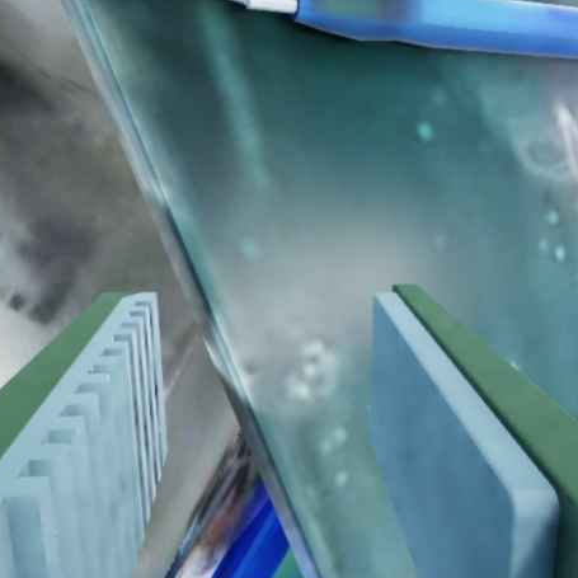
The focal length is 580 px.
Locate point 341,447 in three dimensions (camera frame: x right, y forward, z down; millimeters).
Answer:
(13, 152, 41)

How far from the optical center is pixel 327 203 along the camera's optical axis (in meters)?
0.142

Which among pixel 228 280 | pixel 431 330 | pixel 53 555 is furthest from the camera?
pixel 228 280

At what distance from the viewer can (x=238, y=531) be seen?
36.8 centimetres

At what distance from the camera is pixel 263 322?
14.0 centimetres

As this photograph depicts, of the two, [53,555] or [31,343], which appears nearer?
[53,555]

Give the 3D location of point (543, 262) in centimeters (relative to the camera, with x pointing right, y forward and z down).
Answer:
(7.4, 17.0, -0.8)

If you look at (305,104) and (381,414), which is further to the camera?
(305,104)

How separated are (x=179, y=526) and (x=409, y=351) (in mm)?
415

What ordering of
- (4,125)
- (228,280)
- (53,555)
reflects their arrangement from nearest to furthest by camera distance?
(53,555)
(228,280)
(4,125)

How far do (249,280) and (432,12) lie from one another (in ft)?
0.248

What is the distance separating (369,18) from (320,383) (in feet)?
0.285

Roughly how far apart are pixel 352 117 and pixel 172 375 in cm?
49.8

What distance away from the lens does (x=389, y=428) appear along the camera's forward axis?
0.237ft

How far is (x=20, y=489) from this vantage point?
37mm

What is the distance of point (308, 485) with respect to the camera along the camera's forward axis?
150mm

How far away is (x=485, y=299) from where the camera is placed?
0.164m

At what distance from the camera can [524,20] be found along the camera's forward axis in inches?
5.59

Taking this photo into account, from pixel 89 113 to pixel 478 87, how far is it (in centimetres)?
47.6

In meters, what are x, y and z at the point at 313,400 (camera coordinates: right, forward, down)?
(0.006, 0.147, 0.028)

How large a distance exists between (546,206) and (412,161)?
0.156ft

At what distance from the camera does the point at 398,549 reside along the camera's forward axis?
0.162 meters
